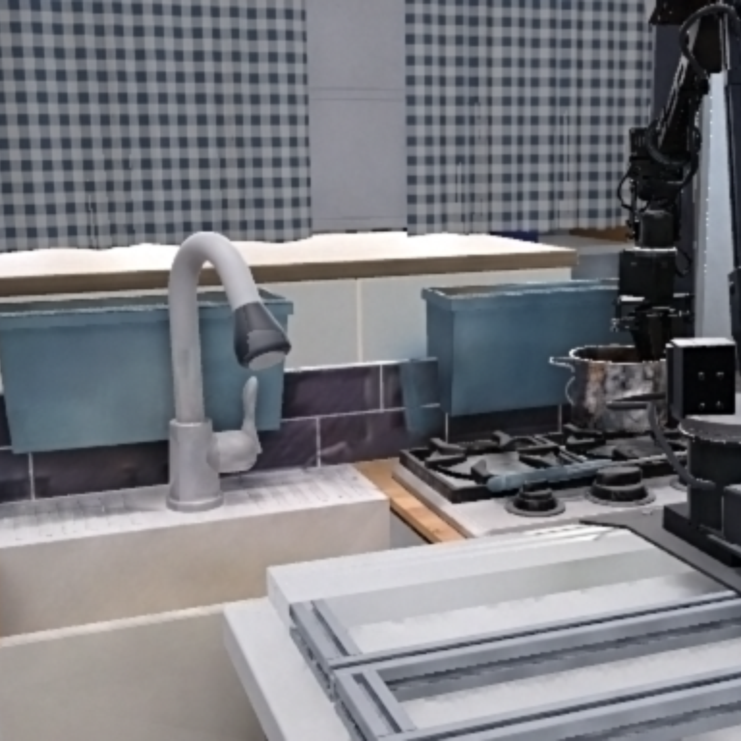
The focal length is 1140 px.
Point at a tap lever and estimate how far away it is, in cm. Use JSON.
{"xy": [230, 450], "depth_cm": 96.2}
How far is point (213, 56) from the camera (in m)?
0.97
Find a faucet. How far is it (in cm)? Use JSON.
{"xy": [251, 327], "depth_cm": 83.8}
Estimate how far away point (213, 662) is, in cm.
78.8
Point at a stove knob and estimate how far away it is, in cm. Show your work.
Pixel: (525, 498)
Endpoints: (517, 494), (553, 494)
Size in the image = 553 − 517 = 36 px
Physical size ≈ 2.9 cm
Distance = focal length × physical size / size in the image = 1140 × 2.9 / 36 = 91.8 cm
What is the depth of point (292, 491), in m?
1.01
